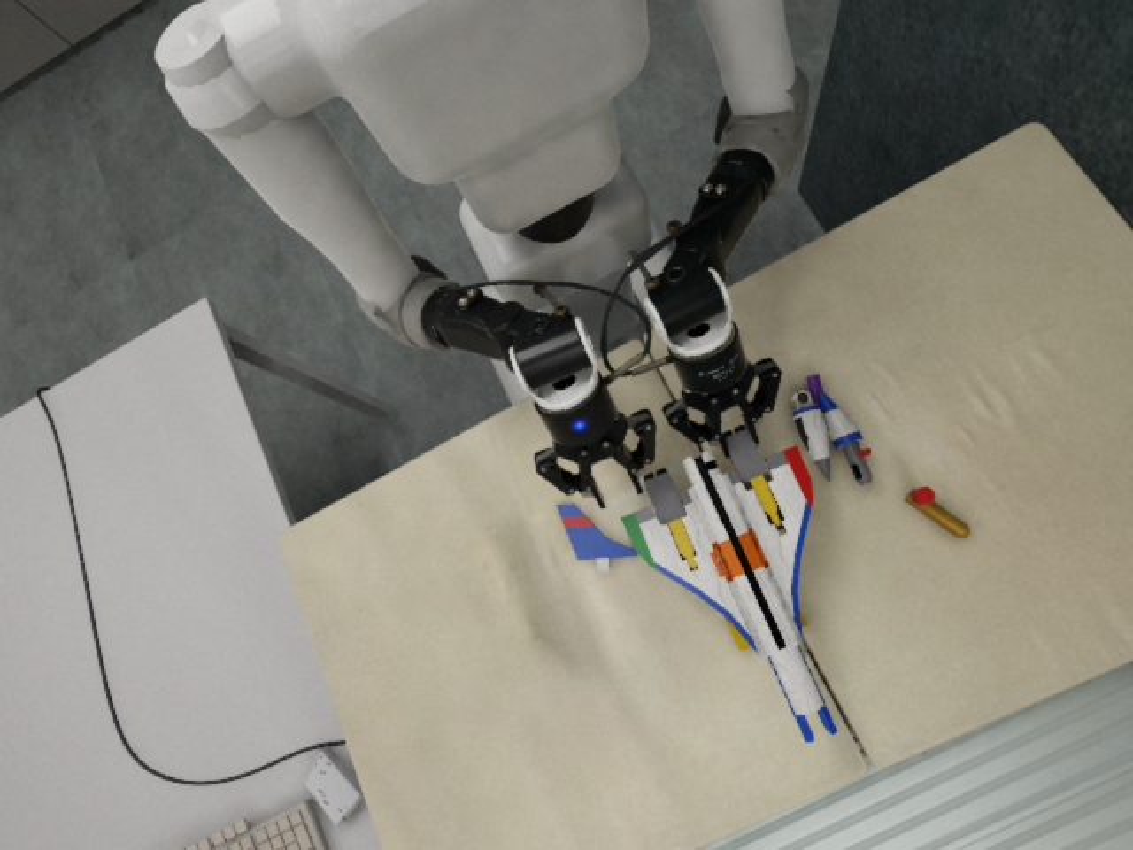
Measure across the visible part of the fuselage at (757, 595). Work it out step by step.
True size ≈ 29.5 cm
Edges: (697, 458), (810, 713)
Apparent size = sqrt((810 - 697)^2 + (713 - 458)^2) = 279 px
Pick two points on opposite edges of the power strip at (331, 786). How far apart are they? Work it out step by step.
True size ≈ 8.7 cm
Edges: (313, 767), (353, 808)
Apparent size = sqrt((353 - 313)^2 + (808 - 767)^2) = 57 px
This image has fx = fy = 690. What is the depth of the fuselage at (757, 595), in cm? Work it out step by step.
Depth = focal length * true size / apparent size = 690 * 29.5 / 279 = 73.0 cm
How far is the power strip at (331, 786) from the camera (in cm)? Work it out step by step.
Depth = focal length * true size / apparent size = 690 * 8.7 / 57 = 105.3 cm
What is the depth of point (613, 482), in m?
0.94
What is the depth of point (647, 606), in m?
0.90
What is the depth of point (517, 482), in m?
0.97
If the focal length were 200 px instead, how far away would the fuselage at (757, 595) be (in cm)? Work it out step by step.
Depth = focal length * true size / apparent size = 200 * 29.5 / 279 = 21.1 cm
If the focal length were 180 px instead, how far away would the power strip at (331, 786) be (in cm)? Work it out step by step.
Depth = focal length * true size / apparent size = 180 * 8.7 / 57 = 27.5 cm
